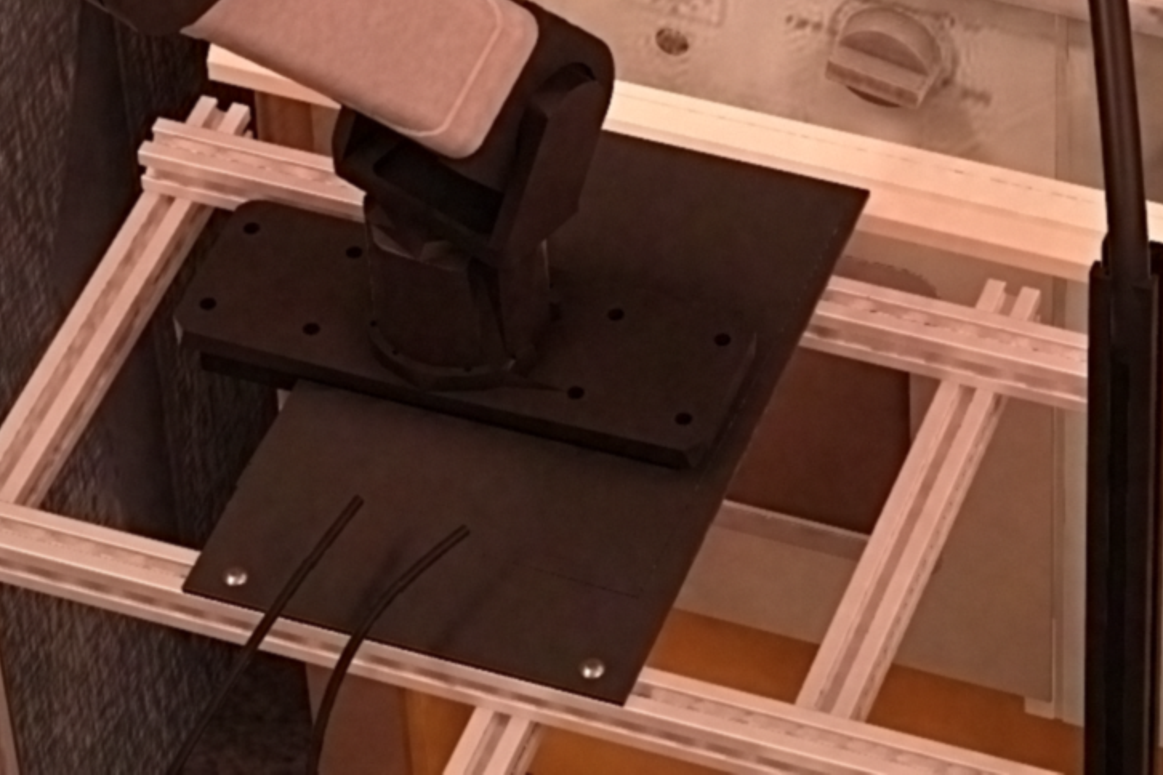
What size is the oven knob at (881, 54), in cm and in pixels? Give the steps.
Actual span ≈ 4.1 cm
Opposite edges: (839, 33), (933, 80)
Span in the image = sqrt((933 - 839)^2 + (80 - 33)^2) = 105 px
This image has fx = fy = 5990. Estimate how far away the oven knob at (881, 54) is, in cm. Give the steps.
Depth = focal length * actual span / span in the image = 5990 * 4.1 / 105 = 233.9 cm
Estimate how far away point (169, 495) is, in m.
2.73
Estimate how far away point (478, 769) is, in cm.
202.1
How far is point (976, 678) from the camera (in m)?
2.56
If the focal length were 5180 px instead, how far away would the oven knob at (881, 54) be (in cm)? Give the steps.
Depth = focal length * actual span / span in the image = 5180 * 4.1 / 105 = 202.3 cm
